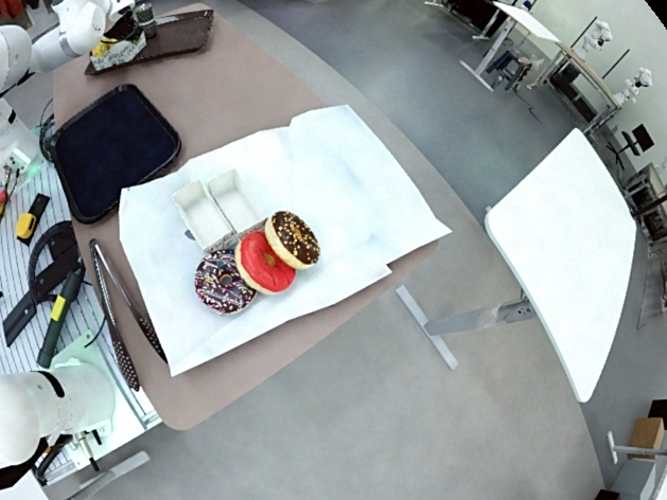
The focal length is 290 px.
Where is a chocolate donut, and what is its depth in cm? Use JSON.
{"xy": [226, 301], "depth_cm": 38.8}
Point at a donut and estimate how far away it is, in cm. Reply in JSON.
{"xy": [283, 242], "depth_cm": 38.4}
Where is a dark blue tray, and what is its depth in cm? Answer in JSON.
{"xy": [99, 172], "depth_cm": 44.7}
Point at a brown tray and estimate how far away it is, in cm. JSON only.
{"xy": [182, 33], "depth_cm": 61.7}
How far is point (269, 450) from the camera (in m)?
1.126
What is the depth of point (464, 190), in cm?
174.1
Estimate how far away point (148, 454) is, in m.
1.007
